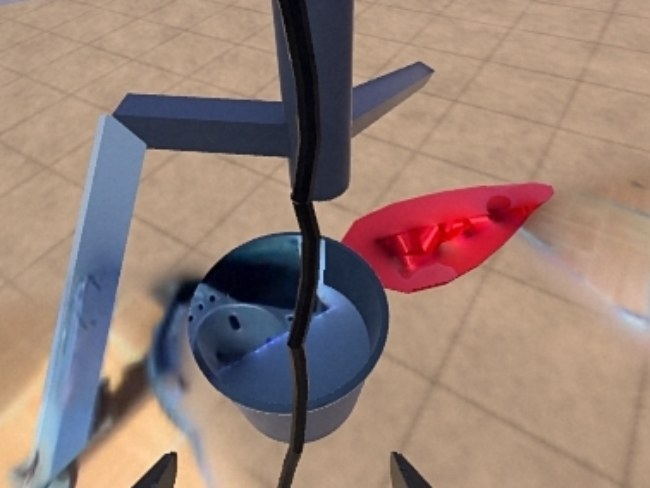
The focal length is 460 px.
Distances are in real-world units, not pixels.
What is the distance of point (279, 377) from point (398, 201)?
549mm

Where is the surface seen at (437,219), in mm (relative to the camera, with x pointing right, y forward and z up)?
(252, 1064, 63)

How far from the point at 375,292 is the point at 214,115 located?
363 millimetres

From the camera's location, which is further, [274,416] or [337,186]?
[337,186]

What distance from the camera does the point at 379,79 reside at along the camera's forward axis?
0.980m

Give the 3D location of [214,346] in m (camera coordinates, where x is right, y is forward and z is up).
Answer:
(-0.184, 0.767, -0.162)

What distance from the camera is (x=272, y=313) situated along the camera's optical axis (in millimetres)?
824

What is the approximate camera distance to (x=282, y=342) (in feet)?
2.590

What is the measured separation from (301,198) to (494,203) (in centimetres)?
105.2

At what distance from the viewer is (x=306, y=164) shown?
0.117 metres

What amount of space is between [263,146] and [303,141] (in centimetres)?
56.4

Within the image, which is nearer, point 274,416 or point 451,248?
point 274,416

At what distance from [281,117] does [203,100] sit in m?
0.127

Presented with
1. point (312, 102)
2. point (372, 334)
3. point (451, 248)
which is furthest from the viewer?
point (451, 248)

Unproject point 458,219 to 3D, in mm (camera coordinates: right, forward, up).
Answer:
(297, 1062, 63)

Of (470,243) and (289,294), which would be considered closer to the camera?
(289,294)

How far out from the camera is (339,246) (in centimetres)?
77.4

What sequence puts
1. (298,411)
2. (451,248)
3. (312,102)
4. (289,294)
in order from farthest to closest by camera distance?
1. (451,248)
2. (289,294)
3. (298,411)
4. (312,102)

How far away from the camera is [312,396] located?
73.5cm

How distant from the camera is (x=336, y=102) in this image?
1.911 feet

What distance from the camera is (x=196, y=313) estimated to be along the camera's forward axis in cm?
70.4

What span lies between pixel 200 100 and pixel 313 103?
611 millimetres

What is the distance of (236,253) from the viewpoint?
2.530 ft
